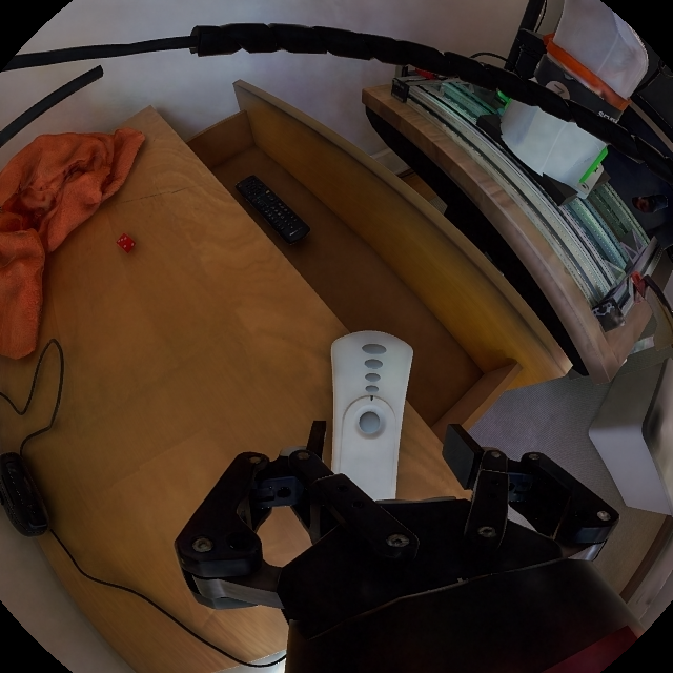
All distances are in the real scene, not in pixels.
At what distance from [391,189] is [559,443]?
119.3cm

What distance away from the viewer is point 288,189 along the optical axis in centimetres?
55.3

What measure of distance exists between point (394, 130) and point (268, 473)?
1.718 ft

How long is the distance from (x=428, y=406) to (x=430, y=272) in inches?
8.03

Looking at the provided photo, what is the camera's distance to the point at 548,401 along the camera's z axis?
0.96 meters

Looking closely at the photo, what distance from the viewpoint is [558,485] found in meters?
0.08

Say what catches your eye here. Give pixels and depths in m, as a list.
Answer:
- black remote control [284,226]: 0.493 m
- white remote control [372,394]: 0.194 m

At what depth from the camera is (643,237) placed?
28.1cm

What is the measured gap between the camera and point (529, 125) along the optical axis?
242 millimetres

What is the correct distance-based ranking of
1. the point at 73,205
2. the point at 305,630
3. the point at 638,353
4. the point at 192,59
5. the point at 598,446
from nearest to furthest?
the point at 305,630 → the point at 73,205 → the point at 192,59 → the point at 598,446 → the point at 638,353

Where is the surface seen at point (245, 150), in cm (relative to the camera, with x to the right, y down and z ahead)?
(-22.1, -45.1, 59.4)

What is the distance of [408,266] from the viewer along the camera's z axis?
0.45 meters

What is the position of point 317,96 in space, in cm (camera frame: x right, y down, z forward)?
(-5.7, -70.8, 66.5)

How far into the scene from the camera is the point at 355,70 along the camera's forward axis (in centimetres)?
64.0

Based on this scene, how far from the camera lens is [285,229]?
19.31 inches

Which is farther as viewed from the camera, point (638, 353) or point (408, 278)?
point (638, 353)

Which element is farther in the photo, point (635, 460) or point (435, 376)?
point (635, 460)

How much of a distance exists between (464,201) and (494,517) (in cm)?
42.9
